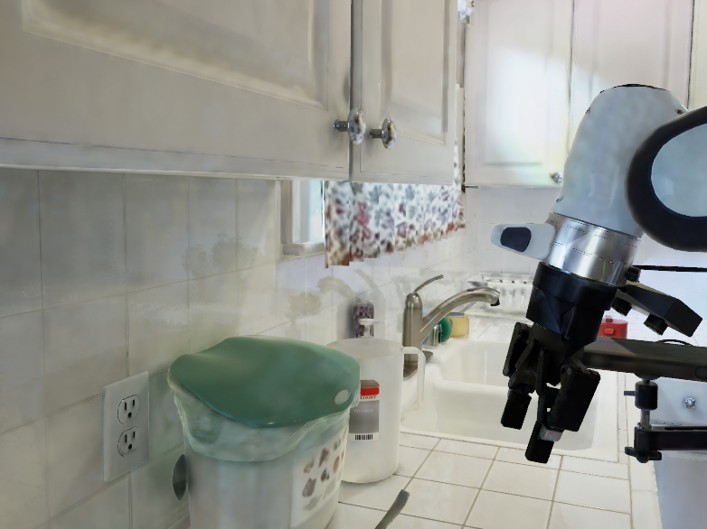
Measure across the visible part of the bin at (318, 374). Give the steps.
Physical span: about 24.7 cm
Edge pixels: (178, 381), (359, 381)
Span in the image = 359 - 178 = 181 px
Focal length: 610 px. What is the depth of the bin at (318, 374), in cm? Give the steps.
Depth = focal length * physical span / span in the image = 610 * 24.7 / 181 = 83.2 cm
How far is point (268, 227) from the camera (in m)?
1.017
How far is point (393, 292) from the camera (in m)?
1.614
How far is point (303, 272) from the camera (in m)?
1.136
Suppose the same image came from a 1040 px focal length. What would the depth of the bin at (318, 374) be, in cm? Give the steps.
Depth = focal length * physical span / span in the image = 1040 * 24.7 / 181 = 141.9 cm
